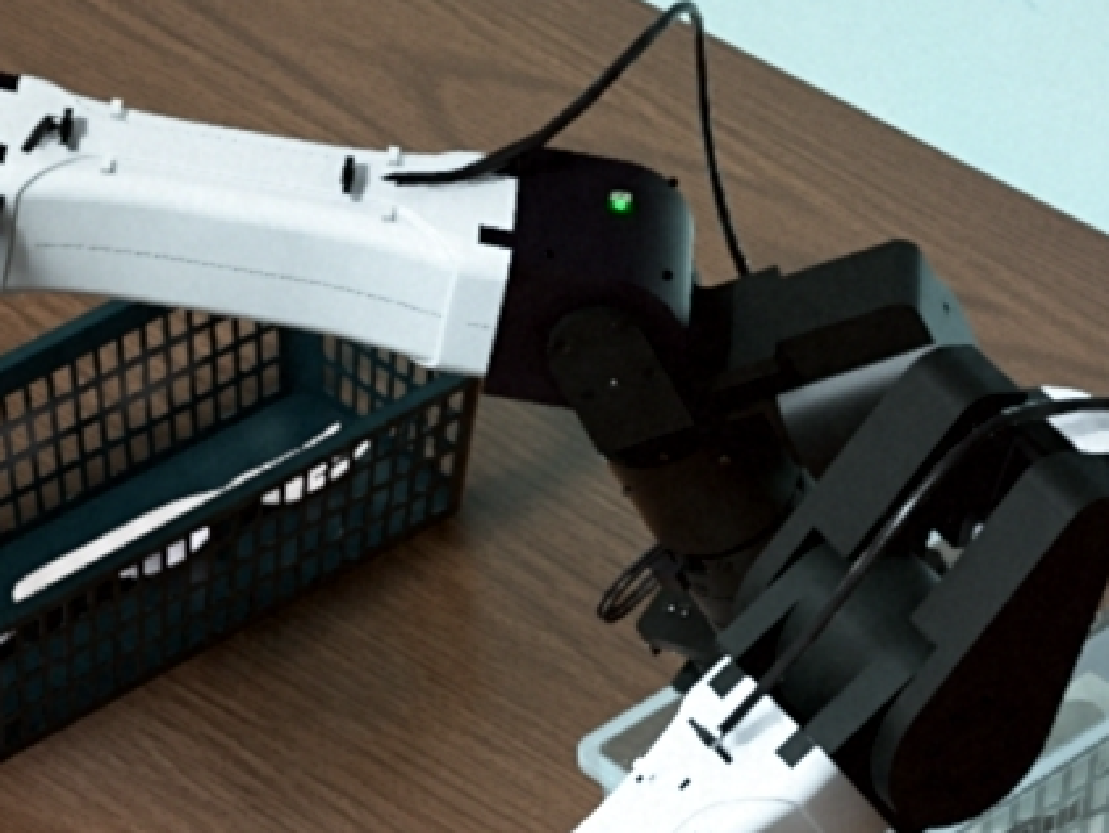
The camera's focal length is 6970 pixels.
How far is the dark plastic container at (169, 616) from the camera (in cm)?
271.7
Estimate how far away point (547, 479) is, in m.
2.73
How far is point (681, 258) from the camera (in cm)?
232.0
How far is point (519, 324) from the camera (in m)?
2.30
